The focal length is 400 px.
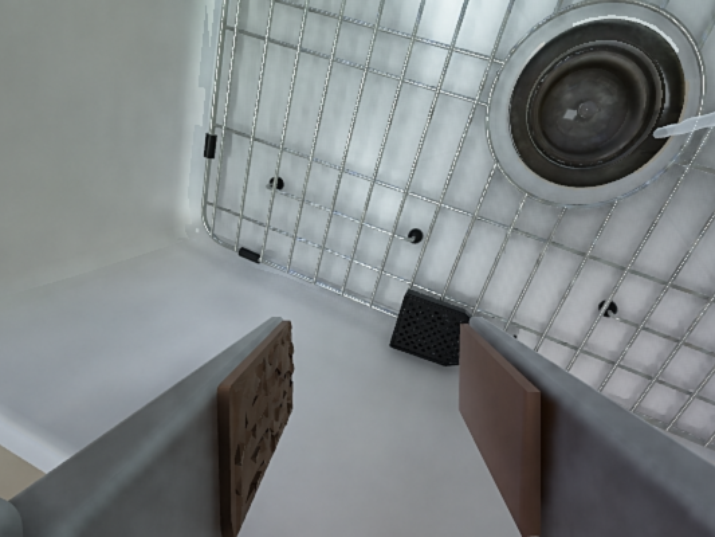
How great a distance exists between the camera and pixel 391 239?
315 millimetres

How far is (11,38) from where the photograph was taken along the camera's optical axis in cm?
22.3

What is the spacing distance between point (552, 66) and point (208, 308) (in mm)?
314

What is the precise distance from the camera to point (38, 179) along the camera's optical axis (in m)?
0.263

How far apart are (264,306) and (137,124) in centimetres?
17.4

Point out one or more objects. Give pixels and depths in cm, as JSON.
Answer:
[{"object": "stainless sink grid", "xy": [604, 310], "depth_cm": 27.8}, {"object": "black perforated plate", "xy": [425, 317], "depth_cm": 32.0}, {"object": "sink drain strainer", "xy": [600, 113], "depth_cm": 29.1}]

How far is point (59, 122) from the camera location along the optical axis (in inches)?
10.31

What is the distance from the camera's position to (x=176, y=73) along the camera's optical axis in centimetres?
32.9

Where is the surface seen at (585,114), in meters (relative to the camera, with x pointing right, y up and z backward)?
(0.164, 0.110, -0.278)

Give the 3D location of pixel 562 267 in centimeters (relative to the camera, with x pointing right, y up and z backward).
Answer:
(15.9, 0.0, -30.1)

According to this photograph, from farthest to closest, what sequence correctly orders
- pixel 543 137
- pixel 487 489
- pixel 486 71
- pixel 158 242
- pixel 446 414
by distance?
pixel 158 242
pixel 543 137
pixel 446 414
pixel 486 71
pixel 487 489

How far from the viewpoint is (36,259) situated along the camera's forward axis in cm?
28.2

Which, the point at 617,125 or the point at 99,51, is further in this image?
the point at 617,125

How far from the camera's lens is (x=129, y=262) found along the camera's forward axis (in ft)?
1.138

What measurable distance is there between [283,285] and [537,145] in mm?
248

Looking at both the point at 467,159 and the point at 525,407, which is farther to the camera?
the point at 467,159

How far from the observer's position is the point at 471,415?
0.094m

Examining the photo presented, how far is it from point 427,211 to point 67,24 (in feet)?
0.870
